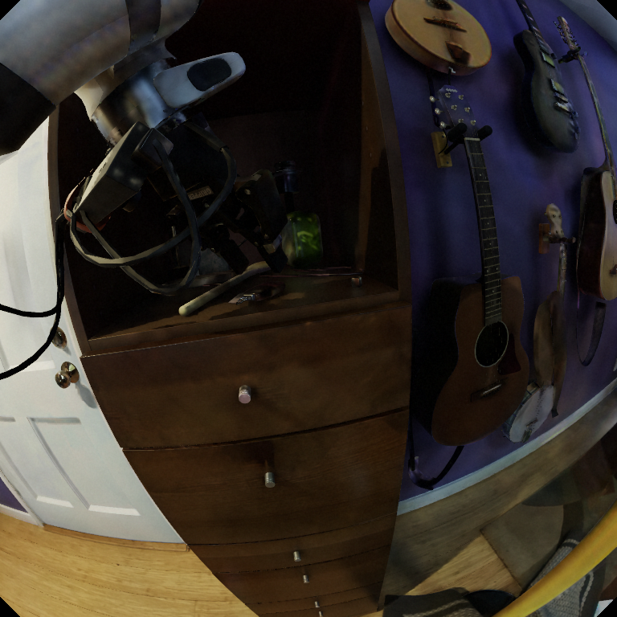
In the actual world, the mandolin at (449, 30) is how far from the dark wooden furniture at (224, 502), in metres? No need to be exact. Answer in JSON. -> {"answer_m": 1.12}
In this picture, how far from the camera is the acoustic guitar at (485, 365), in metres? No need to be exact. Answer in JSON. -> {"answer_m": 0.77}
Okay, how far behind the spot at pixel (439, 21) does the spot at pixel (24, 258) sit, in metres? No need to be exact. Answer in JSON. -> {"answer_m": 0.10}
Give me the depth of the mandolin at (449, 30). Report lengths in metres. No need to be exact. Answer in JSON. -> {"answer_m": 0.45}
